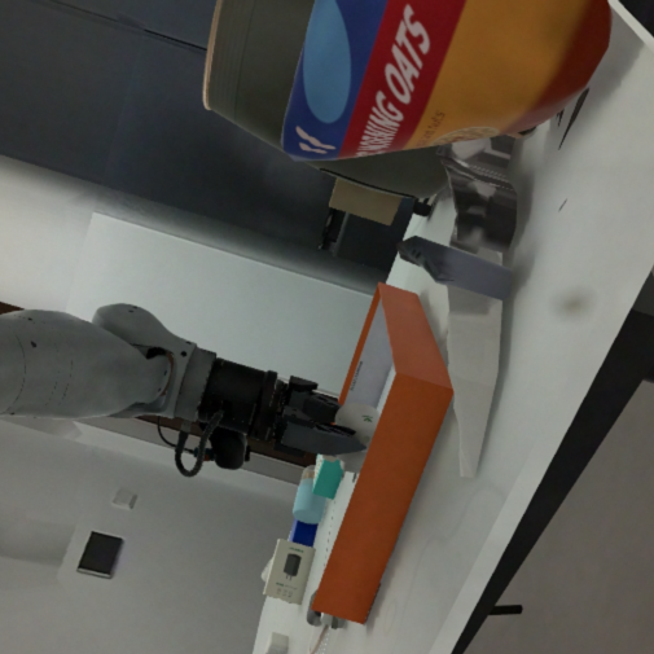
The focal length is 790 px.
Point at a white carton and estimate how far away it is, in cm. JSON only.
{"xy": [286, 567], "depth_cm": 108.3}
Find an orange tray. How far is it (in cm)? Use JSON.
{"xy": [381, 368], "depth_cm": 91.3}
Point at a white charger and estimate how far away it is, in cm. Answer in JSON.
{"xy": [275, 641], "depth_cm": 107.3}
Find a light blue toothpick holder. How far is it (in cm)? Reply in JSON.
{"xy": [312, 510], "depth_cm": 110.5}
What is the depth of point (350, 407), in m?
0.839
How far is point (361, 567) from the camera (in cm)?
63.7
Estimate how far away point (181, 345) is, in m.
0.799
